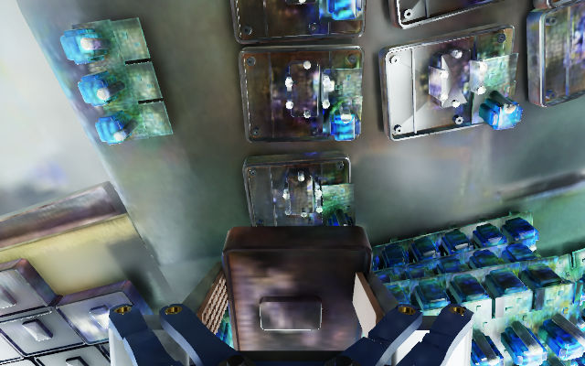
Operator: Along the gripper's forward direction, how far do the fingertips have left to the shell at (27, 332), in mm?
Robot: 210 mm
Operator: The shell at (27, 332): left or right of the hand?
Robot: left
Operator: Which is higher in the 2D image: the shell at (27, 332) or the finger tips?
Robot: the finger tips
